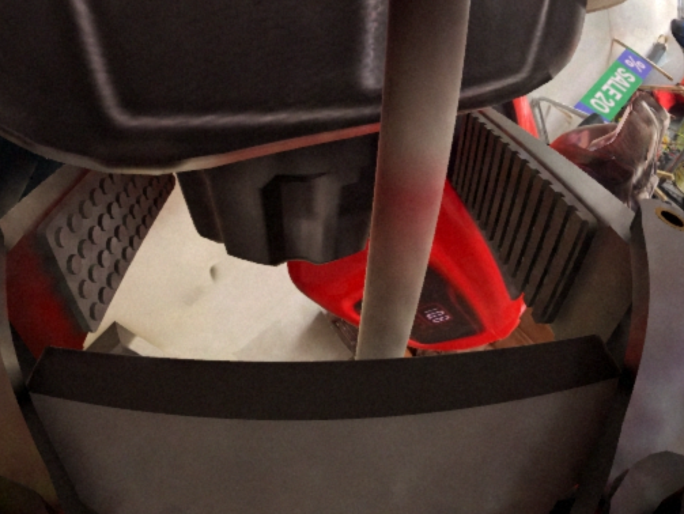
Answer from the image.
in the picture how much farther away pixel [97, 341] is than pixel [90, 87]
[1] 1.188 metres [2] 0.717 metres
[1]
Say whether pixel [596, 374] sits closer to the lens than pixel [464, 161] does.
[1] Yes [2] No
[1]
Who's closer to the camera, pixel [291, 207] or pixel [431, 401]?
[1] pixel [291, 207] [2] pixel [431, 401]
[2]
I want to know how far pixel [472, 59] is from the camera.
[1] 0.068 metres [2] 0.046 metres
[2]
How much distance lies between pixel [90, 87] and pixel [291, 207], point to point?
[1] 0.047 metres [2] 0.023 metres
[1]
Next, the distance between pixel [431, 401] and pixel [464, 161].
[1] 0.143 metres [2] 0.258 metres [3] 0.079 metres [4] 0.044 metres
[3]
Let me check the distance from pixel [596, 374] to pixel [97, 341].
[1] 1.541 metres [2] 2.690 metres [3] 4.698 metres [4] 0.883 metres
[1]
